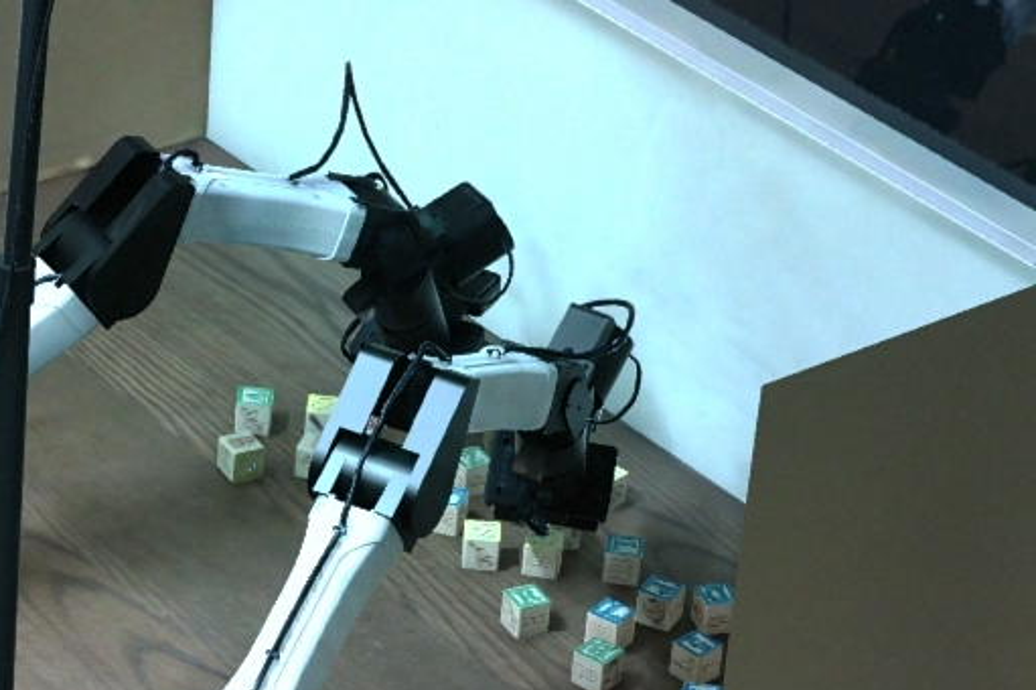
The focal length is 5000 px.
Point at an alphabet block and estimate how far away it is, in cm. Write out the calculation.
Location: (657, 595)
Edge pixels: (652, 626), (667, 580)
Apparent size = sqrt((667 - 652)^2 + (626 - 580)^2) = 48 px
Real size: about 4.0 cm
Distance from the camera = focal length * real size / apparent size = 5000 * 4.0 / 48 = 416.7 cm
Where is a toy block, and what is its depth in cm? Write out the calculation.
Location: (692, 664)
Edge pixels: (671, 653), (721, 659)
Apparent size = sqrt((721 - 671)^2 + (659 - 653)^2) = 50 px
Real size: about 4.1 cm
Distance from the camera = focal length * real size / apparent size = 5000 * 4.1 / 50 = 410.0 cm
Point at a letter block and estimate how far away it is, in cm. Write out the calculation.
Location: (590, 662)
Edge pixels: (574, 662), (622, 669)
Apparent size = sqrt((622 - 574)^2 + (669 - 662)^2) = 49 px
Real size: about 4.0 cm
Distance from the camera = focal length * real size / apparent size = 5000 * 4.0 / 49 = 408.2 cm
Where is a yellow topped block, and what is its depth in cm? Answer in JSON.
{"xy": [544, 553], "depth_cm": 415.8}
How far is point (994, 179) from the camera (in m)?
3.992
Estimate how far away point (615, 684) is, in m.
4.040
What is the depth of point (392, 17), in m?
4.522
